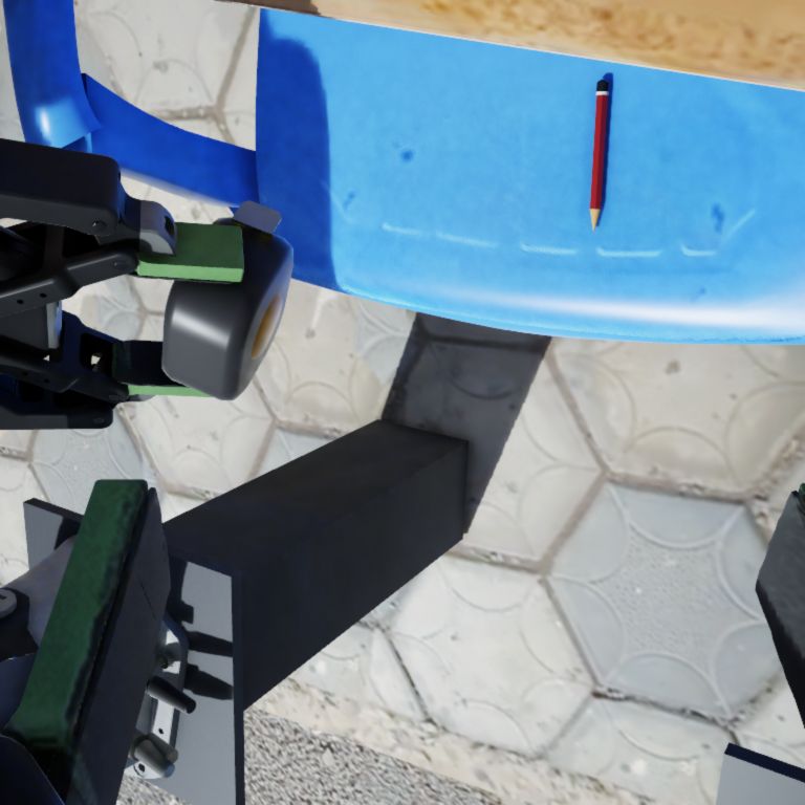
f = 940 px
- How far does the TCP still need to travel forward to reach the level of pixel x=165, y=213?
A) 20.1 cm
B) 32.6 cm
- A) 20.1 cm
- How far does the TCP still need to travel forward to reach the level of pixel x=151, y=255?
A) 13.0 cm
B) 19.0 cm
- B) 19.0 cm
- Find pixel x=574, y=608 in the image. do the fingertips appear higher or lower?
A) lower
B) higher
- B) higher
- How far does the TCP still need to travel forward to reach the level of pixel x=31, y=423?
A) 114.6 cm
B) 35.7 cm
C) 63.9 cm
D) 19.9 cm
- D) 19.9 cm
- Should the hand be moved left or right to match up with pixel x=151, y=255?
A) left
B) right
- A) left
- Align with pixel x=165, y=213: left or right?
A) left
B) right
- A) left
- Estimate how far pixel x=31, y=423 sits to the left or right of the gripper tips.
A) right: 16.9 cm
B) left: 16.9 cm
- B) left: 16.9 cm
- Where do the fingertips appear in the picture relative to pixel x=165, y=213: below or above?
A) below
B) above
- A) below
